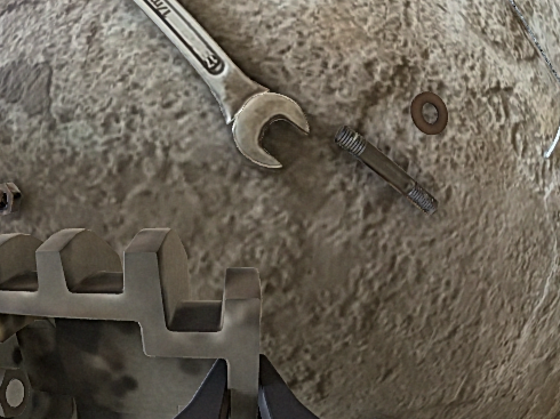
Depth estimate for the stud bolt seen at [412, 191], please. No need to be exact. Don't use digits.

Sixteen centimetres.

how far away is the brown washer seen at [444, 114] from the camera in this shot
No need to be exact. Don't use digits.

Seventeen centimetres.

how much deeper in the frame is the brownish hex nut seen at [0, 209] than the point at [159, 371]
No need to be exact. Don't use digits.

Four centimetres.

